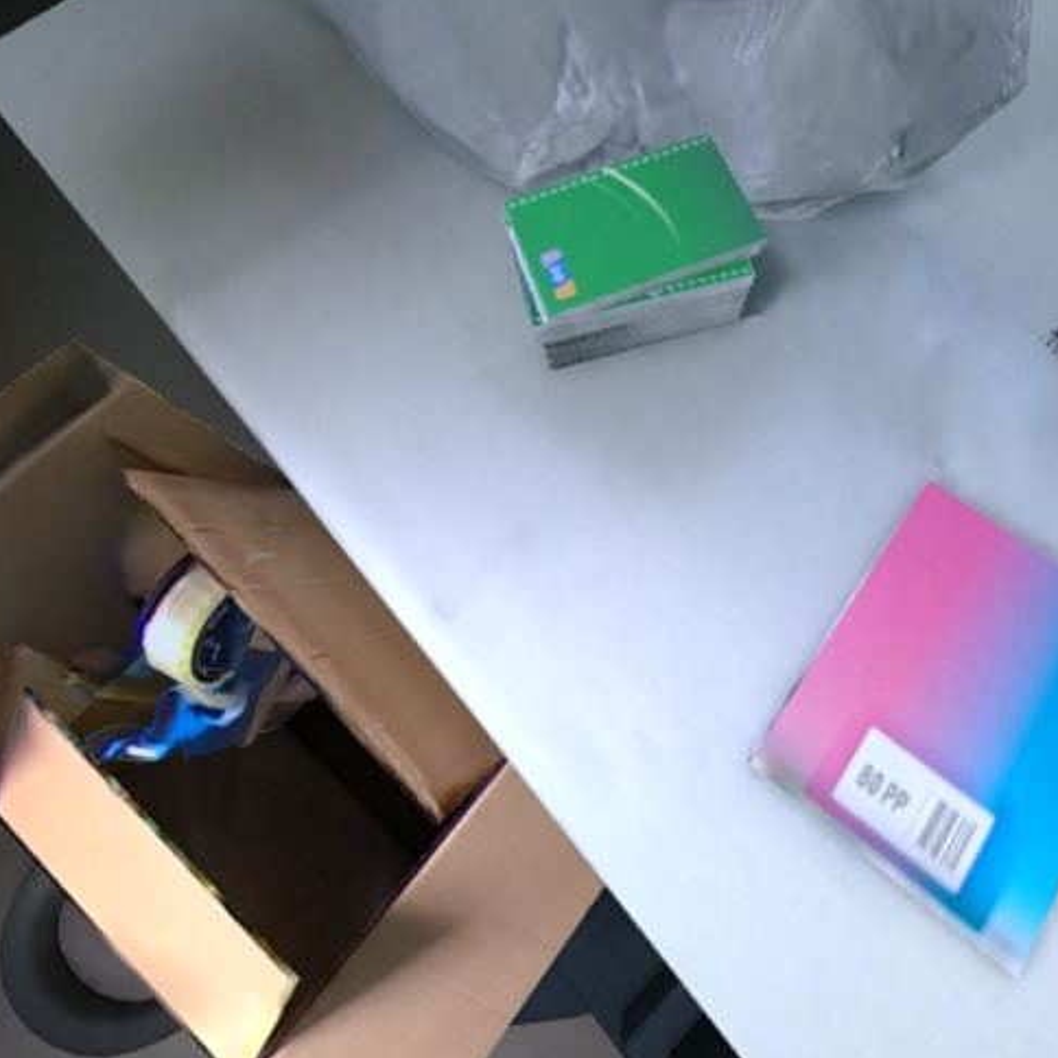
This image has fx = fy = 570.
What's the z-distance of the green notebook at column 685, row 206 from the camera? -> 0.324 m
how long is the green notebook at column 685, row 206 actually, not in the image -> 0.130 m
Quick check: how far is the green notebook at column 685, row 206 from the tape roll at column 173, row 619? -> 0.394 m
